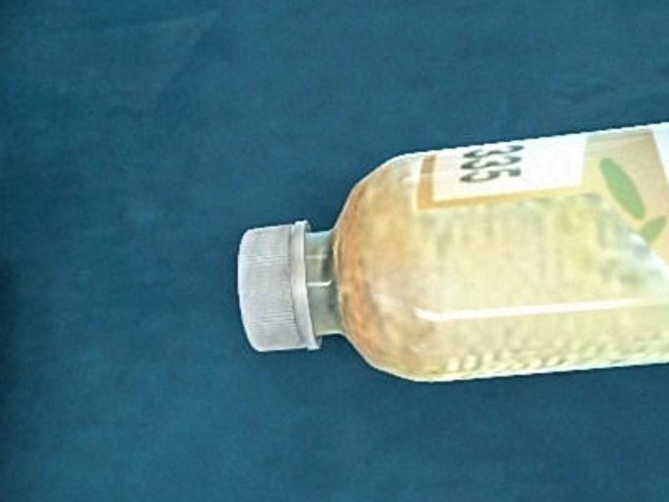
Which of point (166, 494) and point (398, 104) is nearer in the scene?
point (166, 494)

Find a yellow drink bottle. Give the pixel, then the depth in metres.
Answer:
[531,271], 0.103 metres

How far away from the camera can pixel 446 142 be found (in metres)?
0.177

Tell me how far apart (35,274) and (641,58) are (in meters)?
0.248

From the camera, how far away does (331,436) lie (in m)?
0.153

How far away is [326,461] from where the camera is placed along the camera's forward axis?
15.1cm

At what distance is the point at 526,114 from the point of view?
0.582ft

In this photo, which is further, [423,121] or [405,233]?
[423,121]

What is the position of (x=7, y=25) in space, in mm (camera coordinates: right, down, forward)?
(-155, -107, 210)

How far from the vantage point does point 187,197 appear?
179 millimetres

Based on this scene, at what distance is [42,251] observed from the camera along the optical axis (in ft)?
0.583

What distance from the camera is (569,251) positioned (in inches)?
4.06

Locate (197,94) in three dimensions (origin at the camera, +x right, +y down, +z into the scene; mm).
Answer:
(-58, -66, 191)

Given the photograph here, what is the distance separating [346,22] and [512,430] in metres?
0.168

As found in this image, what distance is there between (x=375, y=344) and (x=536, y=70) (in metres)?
0.137

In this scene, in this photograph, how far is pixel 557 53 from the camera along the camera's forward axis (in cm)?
18.3

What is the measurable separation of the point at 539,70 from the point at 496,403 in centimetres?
12.7

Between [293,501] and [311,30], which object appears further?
[311,30]
